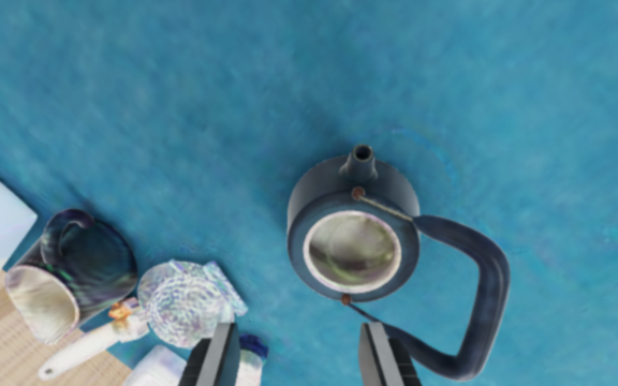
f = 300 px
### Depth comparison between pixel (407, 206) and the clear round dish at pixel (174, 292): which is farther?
The clear round dish at pixel (174, 292).

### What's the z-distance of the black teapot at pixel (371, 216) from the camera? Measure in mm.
172 millimetres.

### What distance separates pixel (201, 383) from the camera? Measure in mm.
86 millimetres.

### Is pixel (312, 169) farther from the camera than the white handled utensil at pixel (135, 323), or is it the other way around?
The white handled utensil at pixel (135, 323).

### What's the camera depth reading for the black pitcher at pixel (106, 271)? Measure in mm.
247 millimetres.

